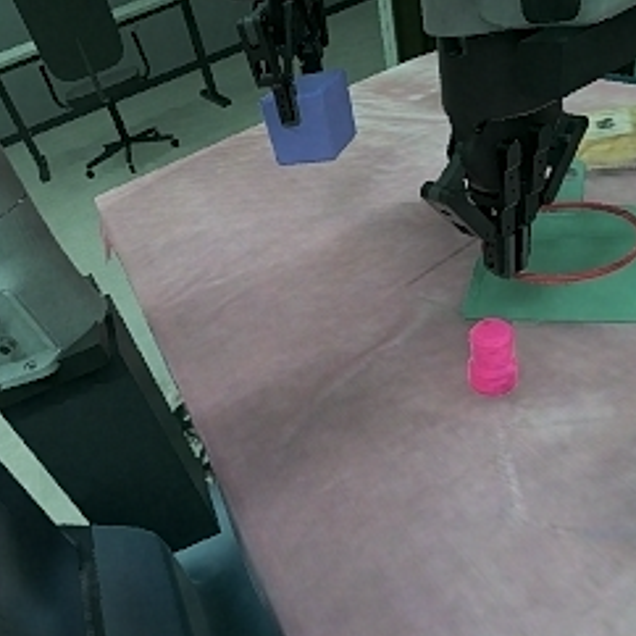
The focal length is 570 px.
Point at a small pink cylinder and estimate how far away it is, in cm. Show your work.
Pixel: (490, 374)
Opposite edges: (492, 318), (492, 396)
Apparent size = 396 - 318 = 78 px
Actual size ≈ 5.5 cm
Depth = focal length * actual size / apparent size = 570 * 5.5 / 78 = 40.2 cm
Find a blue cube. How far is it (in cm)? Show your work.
Pixel: (324, 143)
Opposite edges: (300, 76), (316, 162)
Apparent size = sqrt((316 - 300)^2 + (162 - 76)^2) = 87 px
Actual size ≈ 8.7 cm
Depth = focal length * actual size / apparent size = 570 * 8.7 / 87 = 57.0 cm
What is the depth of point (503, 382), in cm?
39.2
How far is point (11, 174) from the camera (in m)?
0.52
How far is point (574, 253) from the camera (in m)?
0.49
